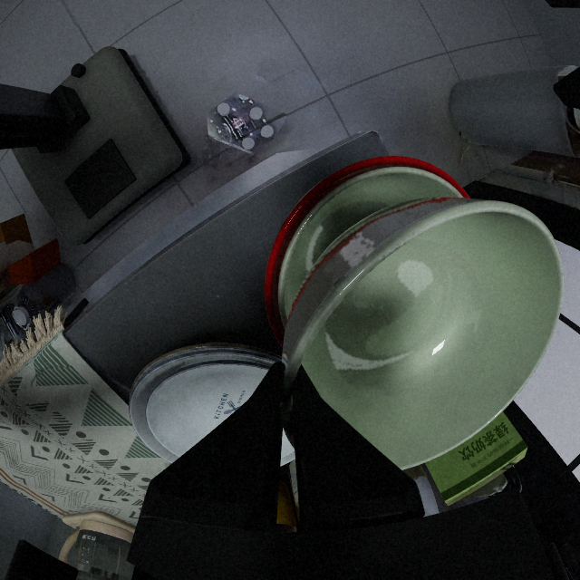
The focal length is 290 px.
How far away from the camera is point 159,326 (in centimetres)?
25.0

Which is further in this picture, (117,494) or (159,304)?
(117,494)

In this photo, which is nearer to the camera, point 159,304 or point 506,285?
point 506,285

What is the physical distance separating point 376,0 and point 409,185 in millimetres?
1163

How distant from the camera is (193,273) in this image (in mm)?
235

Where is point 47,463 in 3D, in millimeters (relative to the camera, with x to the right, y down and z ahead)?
(-415, 297, 318)

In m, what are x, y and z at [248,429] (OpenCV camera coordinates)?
(-0.010, 0.032, 0.063)

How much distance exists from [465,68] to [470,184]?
1.736 feet

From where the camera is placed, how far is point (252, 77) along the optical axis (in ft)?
2.603

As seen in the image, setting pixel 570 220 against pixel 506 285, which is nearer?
pixel 506 285

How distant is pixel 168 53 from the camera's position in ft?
2.300

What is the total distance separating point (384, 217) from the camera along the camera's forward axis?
9.5 cm

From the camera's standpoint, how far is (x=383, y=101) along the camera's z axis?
2.902 ft

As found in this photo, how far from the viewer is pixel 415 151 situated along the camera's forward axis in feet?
3.231

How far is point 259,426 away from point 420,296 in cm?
13.6

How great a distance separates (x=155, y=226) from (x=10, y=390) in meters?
0.806

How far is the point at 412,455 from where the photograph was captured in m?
0.144
